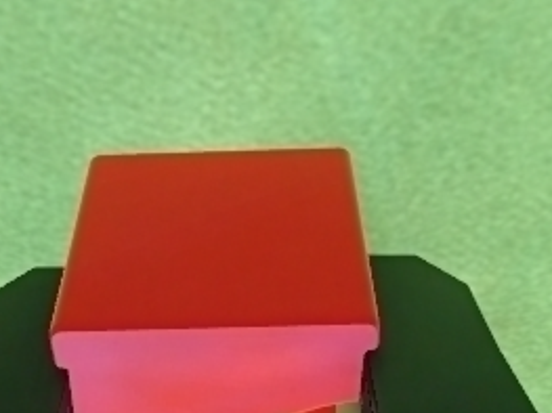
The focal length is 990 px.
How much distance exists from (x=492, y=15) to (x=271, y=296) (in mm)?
71

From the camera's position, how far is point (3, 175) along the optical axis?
0.158 meters

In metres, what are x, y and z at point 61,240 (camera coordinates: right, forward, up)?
(-0.037, 0.168, -0.006)

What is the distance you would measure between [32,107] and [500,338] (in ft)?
0.315

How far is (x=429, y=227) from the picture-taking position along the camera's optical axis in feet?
0.551

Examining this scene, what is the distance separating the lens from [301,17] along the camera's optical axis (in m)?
0.140

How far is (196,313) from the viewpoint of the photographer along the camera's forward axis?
0.086 metres

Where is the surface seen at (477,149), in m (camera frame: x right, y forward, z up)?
(0.032, 0.157, 0.009)

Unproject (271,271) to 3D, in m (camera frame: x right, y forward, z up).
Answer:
(0.000, 0.091, -0.006)

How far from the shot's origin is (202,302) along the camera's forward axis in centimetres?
8.7

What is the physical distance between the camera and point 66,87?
0.483 ft

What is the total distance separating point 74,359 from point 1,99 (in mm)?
73

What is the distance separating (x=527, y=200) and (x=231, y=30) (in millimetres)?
58

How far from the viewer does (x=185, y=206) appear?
0.099m

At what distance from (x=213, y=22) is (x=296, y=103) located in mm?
19

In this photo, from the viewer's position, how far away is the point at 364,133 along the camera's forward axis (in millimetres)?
154

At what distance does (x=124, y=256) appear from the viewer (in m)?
0.093
